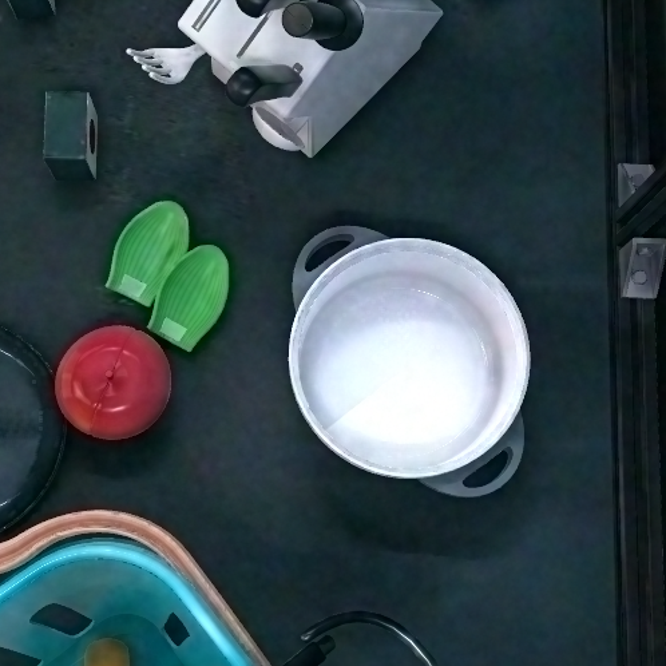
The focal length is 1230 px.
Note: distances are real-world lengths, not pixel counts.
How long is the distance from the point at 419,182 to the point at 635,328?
14.0 centimetres

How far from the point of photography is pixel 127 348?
0.601m

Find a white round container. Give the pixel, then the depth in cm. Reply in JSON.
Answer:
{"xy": [441, 326], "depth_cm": 64.9}

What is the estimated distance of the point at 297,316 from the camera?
591 mm

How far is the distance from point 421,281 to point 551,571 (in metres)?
0.164

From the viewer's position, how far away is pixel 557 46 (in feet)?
2.251

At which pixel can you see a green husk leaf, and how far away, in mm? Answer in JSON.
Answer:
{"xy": [177, 302], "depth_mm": 641}

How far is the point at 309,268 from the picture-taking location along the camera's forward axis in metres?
0.655

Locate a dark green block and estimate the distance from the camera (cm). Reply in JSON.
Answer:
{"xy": [78, 159], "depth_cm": 62.4}

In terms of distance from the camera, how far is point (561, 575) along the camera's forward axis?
24.85 inches

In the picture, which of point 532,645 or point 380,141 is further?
point 380,141

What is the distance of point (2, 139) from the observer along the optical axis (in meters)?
0.660

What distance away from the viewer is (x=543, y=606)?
0.628 meters

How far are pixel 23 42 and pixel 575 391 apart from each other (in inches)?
13.84

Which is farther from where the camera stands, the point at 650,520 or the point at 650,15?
the point at 650,15

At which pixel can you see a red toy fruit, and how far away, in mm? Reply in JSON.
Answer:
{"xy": [125, 389], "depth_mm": 597}

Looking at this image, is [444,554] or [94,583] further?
[444,554]

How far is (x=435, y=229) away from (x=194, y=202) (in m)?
0.130

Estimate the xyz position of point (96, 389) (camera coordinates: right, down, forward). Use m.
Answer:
(-0.113, 0.027, 0.596)

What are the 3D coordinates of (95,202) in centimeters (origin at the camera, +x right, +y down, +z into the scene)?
(-12.5, -6.9, 65.6)

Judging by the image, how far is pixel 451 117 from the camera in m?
0.675
